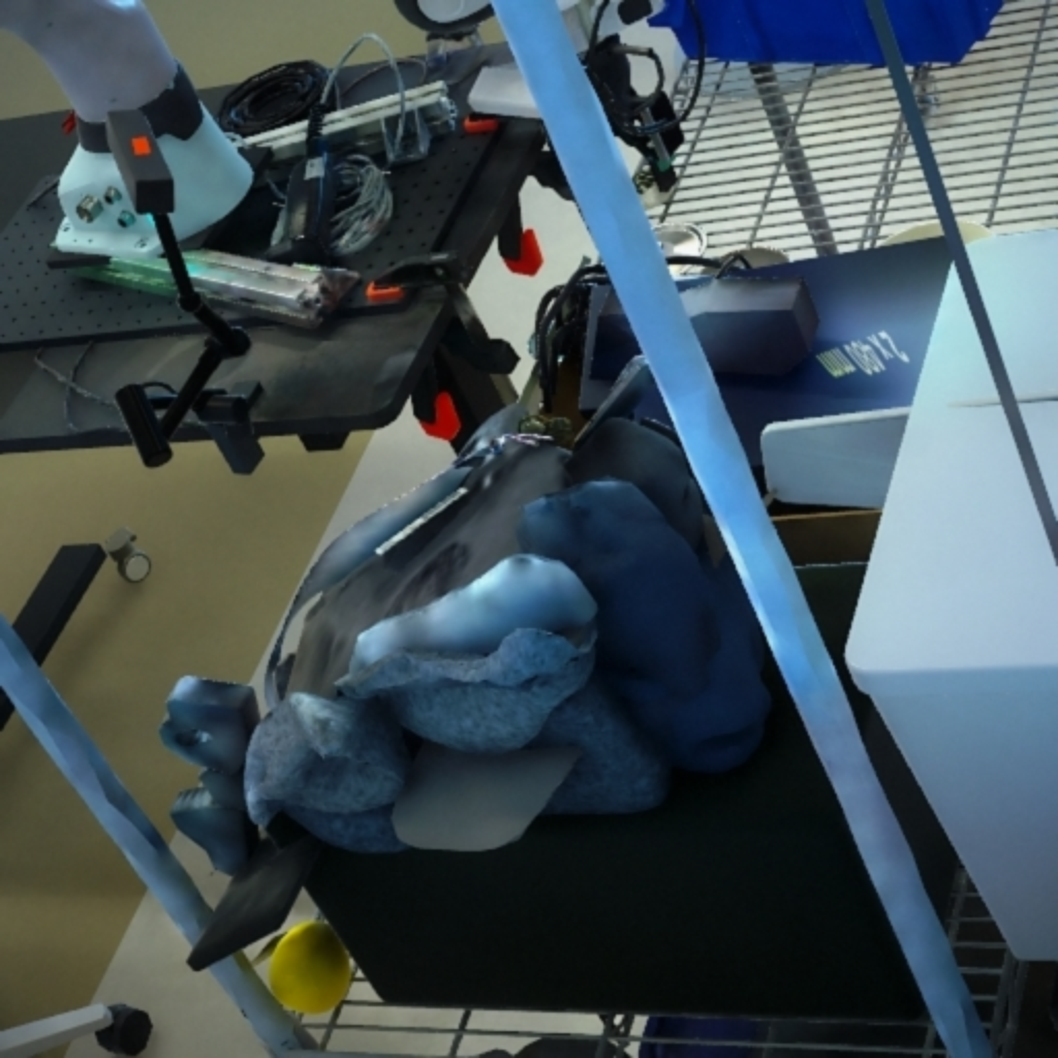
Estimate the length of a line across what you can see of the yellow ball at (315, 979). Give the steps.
True size ≈ 6.2 cm
Edge pixels: (282, 934), (335, 1006)
Apparent size = √((335 − 282)² + (1006 − 934)²) = 89 px
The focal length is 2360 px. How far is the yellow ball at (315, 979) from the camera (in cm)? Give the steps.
Distance from the camera = focal length × true size / apparent size = 2360 × 6.2 / 89 = 164.4 cm
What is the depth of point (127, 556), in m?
3.371
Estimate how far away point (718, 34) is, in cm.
237.1
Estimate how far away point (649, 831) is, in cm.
138.9
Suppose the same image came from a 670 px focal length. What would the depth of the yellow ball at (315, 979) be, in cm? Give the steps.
Distance from the camera = focal length × true size / apparent size = 670 × 6.2 / 89 = 46.7 cm
